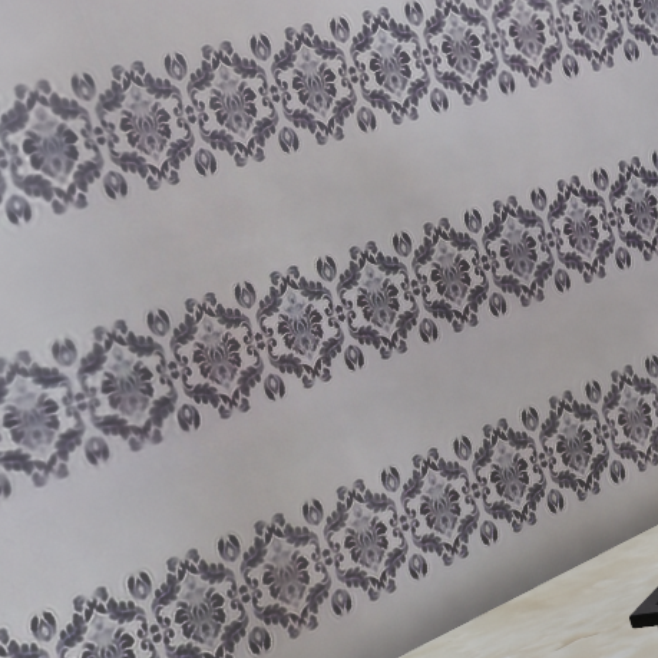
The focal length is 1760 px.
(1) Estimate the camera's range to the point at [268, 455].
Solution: In this image, the depth of the point at [268, 455] is roughly 101.4 centimetres.
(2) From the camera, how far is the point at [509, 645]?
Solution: The camera sees the point at [509, 645] at a depth of 98.6 centimetres.
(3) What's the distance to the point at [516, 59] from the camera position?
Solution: Relative to the camera, the point at [516, 59] sits at a depth of 115.5 centimetres.
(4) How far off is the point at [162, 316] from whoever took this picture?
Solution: The point at [162, 316] has a depth from the camera of 98.6 centimetres.
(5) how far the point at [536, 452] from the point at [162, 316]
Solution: Straight-line distance, the point at [536, 452] to the point at [162, 316]: 28.0 centimetres.
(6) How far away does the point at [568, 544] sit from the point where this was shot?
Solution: In camera coordinates, the point at [568, 544] has a depth of 113.4 centimetres.
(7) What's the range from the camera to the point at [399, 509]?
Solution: From the viewpoint of this photo, the point at [399, 509] is 106.2 centimetres away.
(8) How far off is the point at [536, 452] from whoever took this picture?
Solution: From the lens, the point at [536, 452] is about 112.8 centimetres away.
